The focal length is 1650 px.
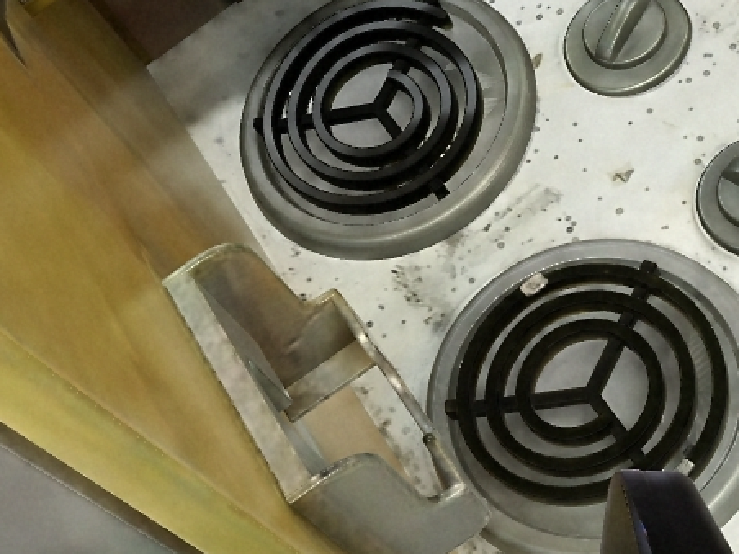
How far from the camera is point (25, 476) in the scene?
0.265 m

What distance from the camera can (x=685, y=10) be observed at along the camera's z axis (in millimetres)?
703

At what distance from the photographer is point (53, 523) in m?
0.281

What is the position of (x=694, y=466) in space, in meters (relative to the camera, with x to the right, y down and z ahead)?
(0.117, 0.069, 0.607)

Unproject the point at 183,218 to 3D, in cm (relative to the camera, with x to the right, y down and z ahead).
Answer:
(-6.0, -1.9, 52.8)

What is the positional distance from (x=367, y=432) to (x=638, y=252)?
130 mm

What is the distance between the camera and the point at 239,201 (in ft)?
2.428

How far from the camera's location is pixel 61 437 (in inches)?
10.22

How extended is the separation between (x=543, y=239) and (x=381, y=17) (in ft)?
0.440

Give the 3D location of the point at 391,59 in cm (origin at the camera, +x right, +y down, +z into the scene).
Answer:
(1.0, -9.6, 73.1)

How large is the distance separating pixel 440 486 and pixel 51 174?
0.333 meters

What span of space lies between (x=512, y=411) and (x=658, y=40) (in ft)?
0.554

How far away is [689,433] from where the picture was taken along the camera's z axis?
62.3cm

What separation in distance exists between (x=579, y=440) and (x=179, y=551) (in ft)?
1.098

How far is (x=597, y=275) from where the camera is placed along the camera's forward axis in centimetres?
64.9

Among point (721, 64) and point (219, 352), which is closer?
point (219, 352)

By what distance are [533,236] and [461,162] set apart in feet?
0.147

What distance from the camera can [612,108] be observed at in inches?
27.50

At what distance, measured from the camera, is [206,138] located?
0.760 m
